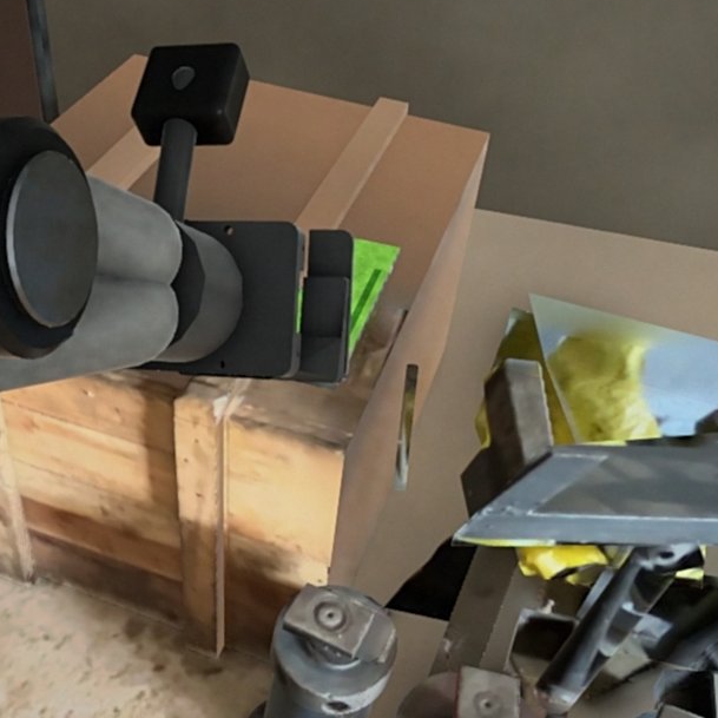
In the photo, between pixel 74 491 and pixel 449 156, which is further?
pixel 449 156

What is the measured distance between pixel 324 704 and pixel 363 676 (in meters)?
0.042

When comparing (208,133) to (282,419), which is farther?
(282,419)

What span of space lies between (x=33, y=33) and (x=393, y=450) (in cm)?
71.7

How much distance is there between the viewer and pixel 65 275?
246 mm

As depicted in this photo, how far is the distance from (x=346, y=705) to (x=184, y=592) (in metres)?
0.246

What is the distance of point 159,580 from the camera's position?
1031mm

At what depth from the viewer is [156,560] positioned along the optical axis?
1006 mm

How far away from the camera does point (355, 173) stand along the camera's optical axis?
109.6cm

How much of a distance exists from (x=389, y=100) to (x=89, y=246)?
1.034m

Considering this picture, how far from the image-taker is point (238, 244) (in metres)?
0.392

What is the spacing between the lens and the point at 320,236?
41.5cm

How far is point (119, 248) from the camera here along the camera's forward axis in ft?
1.060

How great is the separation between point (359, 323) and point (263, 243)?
1.718 feet

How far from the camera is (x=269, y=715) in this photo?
2.981 ft

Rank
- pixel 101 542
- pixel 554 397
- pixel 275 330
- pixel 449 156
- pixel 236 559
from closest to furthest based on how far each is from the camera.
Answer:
pixel 275 330 < pixel 236 559 < pixel 101 542 < pixel 554 397 < pixel 449 156

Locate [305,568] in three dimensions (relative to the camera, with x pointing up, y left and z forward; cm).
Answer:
(-20.7, 5.3, 92.5)

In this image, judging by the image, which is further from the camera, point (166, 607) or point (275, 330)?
point (166, 607)

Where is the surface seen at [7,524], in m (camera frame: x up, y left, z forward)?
(-0.184, 0.391, 1.023)

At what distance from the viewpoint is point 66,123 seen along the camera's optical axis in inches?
45.58

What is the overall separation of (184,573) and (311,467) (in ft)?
0.780

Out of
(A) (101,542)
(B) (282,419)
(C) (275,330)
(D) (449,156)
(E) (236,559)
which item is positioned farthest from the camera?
(D) (449,156)

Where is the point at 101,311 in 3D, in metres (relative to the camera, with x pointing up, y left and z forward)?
(0.016, 0.089, 0.319)
